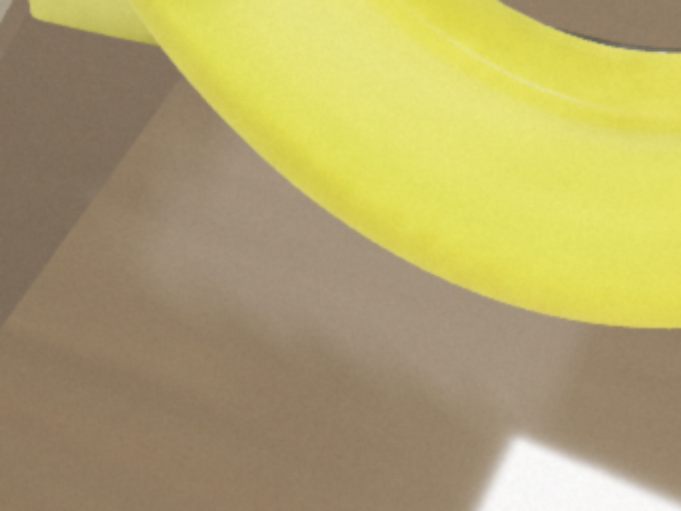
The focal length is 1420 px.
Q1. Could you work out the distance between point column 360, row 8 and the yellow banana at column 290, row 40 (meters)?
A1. 0.010

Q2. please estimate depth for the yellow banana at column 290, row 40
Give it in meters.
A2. 0.185

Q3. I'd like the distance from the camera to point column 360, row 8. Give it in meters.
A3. 0.183

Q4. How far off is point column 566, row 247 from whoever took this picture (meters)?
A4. 0.184

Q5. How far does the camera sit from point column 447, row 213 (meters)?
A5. 0.186

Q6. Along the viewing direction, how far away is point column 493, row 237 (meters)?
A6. 0.186

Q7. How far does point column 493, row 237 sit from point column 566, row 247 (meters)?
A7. 0.010

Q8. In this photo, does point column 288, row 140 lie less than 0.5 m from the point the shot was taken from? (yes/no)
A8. Yes.

